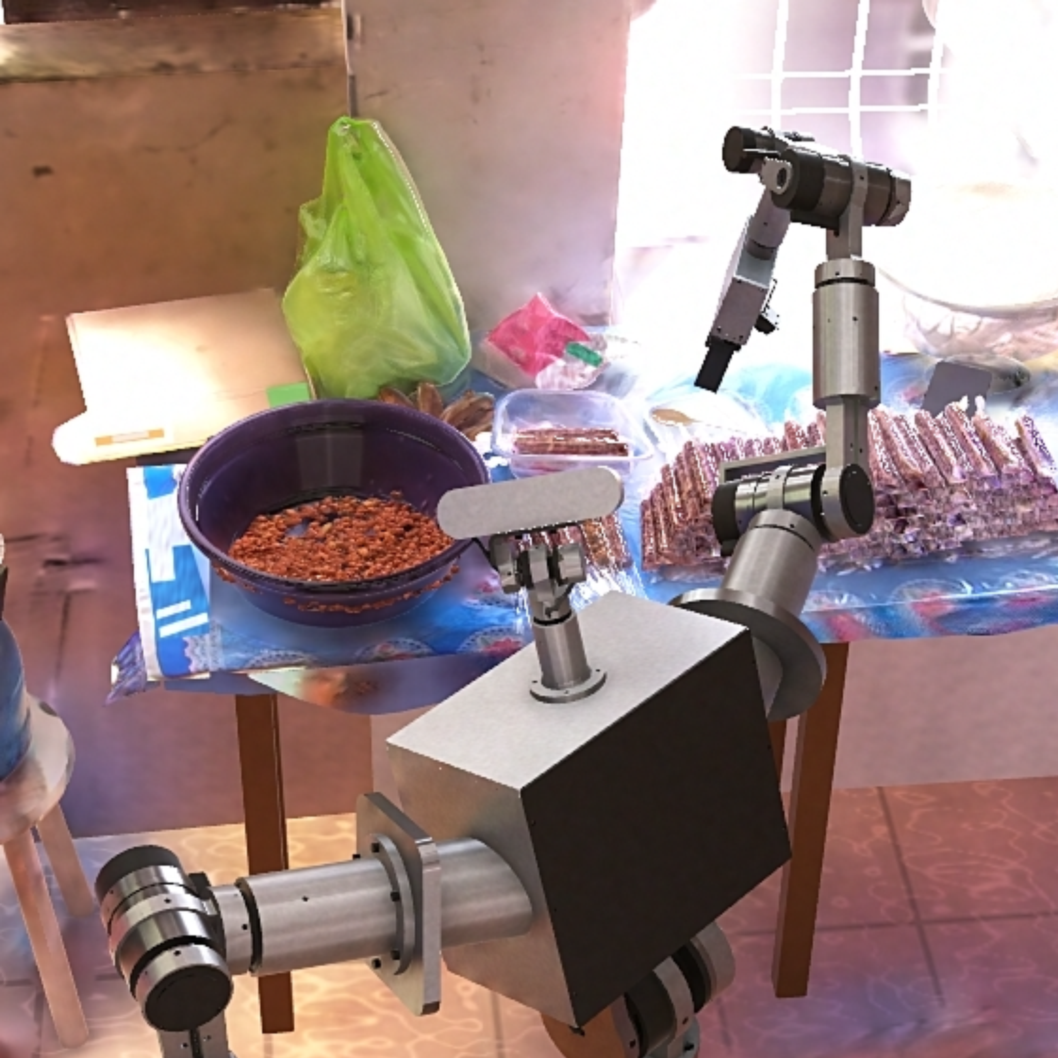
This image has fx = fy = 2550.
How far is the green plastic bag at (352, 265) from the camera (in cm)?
307.3
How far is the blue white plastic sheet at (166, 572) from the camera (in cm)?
286.0
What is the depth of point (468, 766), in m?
2.104
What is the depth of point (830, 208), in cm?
250.9
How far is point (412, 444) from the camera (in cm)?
293.0
